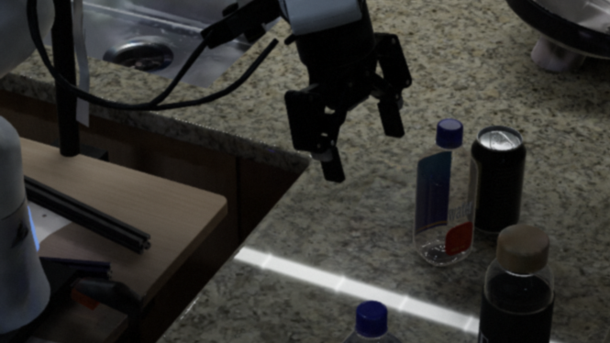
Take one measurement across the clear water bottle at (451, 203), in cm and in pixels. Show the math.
Real size ≈ 7.1 cm
Opposite edges: (414, 201), (475, 205)
Size in the image = √((475 − 414)² + (205 − 201)²) = 61 px
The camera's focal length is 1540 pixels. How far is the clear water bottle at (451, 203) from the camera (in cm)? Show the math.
Distance = focal length × real size ÷ size in the image = 1540 × 7.1 ÷ 61 = 179.2 cm
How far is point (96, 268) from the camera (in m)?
1.82
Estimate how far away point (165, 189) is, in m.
2.01
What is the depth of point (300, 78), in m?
2.16
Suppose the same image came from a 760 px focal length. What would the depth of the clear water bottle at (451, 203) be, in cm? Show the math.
Distance = focal length × real size ÷ size in the image = 760 × 7.1 ÷ 61 = 88.5 cm
